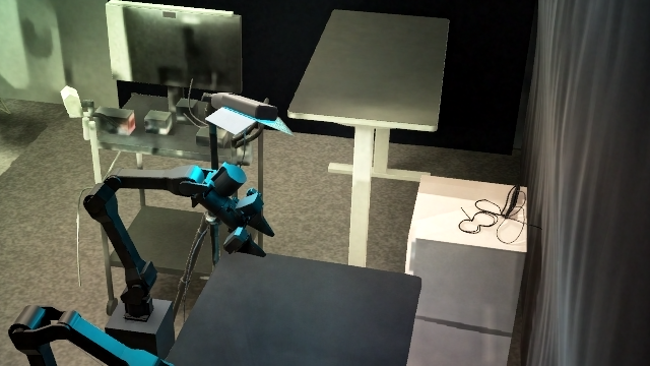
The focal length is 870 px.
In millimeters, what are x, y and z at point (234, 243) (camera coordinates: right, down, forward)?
(-214, 142, 2054)

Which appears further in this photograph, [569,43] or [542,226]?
[542,226]

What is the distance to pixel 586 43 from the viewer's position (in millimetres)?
1923

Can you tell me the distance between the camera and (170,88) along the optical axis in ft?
11.092

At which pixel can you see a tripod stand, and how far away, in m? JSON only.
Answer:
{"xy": [259, 111], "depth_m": 1.844}

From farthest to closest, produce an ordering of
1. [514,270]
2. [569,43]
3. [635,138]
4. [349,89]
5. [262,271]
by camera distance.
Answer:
[349,89] → [514,270] → [262,271] → [569,43] → [635,138]

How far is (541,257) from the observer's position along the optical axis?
123.04 inches

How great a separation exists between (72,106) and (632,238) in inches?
96.52

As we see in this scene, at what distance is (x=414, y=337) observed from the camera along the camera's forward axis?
10.883 ft

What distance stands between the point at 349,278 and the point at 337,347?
29.9cm

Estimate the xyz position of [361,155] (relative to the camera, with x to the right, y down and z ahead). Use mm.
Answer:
(145, -112, 3493)

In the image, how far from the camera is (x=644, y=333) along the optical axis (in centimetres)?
102.8

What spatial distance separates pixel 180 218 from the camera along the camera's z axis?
3771 millimetres

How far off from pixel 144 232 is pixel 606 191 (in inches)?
101.02

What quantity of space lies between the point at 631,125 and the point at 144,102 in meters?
2.542

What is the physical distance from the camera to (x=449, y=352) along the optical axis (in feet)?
10.899

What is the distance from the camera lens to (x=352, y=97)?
3.498 m

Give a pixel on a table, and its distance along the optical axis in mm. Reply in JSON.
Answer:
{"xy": [380, 100], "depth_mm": 3481}

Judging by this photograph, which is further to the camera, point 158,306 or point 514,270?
point 514,270
